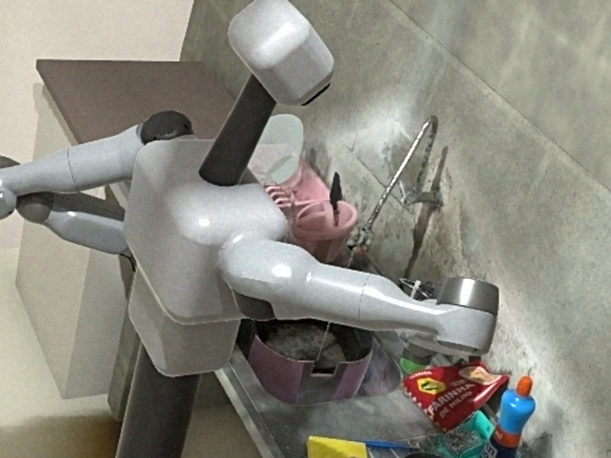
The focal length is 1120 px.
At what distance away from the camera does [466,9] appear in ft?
8.061

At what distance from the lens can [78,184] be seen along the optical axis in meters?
2.113

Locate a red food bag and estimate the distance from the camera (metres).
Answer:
[456, 388], 2.387 metres

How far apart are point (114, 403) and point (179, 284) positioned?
1.573 meters

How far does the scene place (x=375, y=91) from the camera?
109.22 inches

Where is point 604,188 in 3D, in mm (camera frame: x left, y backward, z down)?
(-571, -2125, -78)

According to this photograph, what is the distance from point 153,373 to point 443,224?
794 mm

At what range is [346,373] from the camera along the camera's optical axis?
2470 mm

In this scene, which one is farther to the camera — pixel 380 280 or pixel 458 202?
pixel 458 202

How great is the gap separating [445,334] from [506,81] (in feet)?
2.750

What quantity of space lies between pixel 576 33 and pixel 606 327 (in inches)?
22.58

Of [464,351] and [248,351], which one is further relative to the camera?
[248,351]

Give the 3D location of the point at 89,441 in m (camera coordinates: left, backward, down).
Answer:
(0.624, -3.267, 0.615)

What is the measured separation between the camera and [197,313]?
1.919 meters

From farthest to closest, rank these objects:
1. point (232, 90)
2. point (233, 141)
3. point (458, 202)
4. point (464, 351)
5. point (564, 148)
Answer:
point (232, 90) > point (458, 202) > point (564, 148) > point (233, 141) > point (464, 351)

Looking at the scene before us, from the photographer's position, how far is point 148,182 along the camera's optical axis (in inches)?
77.36

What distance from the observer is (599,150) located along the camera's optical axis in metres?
2.130

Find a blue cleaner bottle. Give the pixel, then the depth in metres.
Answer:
(510, 433), 2.177 metres

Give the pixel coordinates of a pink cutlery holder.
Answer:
(319, 238)

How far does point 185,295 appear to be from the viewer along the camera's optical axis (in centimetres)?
189.5
